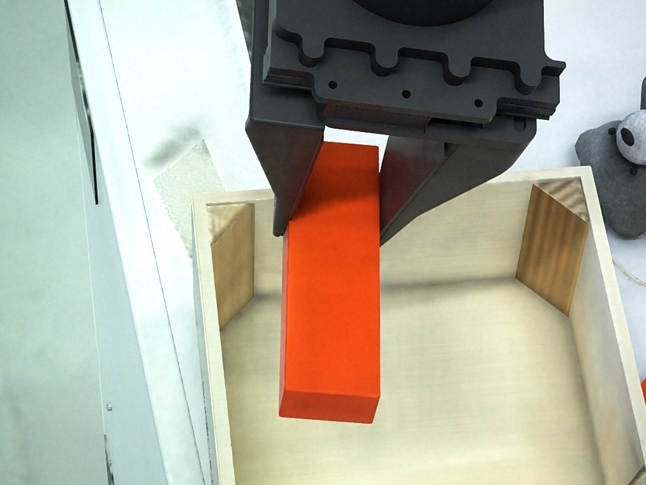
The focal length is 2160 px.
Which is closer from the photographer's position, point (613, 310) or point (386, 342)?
point (613, 310)

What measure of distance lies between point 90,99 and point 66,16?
49 millimetres

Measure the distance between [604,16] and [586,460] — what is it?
0.650ft

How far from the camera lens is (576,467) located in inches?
28.11

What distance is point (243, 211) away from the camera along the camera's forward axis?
2.295 ft

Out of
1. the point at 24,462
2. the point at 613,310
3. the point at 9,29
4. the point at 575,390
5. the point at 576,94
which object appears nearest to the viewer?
the point at 613,310

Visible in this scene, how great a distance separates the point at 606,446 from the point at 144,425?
0.18 metres

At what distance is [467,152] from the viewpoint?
59.6 centimetres

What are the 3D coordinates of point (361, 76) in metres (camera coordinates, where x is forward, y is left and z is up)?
(0.573, -0.010, 0.044)

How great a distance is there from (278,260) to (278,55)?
0.17 metres

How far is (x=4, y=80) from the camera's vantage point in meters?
1.86

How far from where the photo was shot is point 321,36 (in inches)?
22.37

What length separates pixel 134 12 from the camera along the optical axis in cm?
82.8

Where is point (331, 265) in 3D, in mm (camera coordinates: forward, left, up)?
(637, -2, -7)

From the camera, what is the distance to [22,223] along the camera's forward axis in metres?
1.77

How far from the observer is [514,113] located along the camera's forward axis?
590 mm

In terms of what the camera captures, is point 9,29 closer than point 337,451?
No
